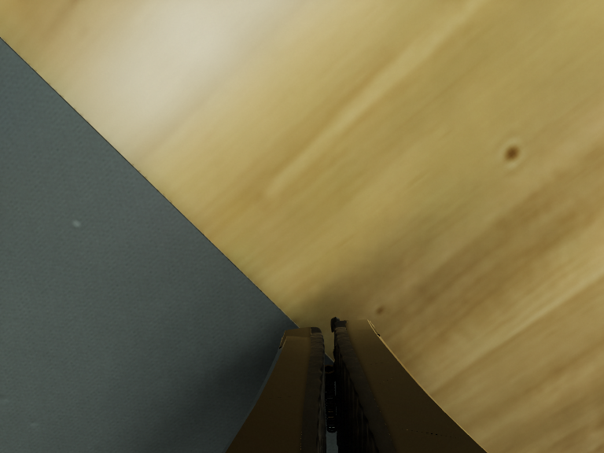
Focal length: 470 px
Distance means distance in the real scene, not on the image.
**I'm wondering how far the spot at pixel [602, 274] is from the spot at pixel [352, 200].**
about 6 centimeters

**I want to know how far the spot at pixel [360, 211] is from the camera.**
about 10 centimeters

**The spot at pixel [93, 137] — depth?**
about 9 centimeters

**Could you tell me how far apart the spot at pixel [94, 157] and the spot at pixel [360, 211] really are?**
about 5 centimeters

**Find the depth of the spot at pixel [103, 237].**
about 10 centimeters

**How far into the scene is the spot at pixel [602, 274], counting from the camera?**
about 10 centimeters

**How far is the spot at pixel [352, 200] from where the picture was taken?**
about 10 centimeters

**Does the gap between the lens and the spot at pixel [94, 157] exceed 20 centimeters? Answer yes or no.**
no

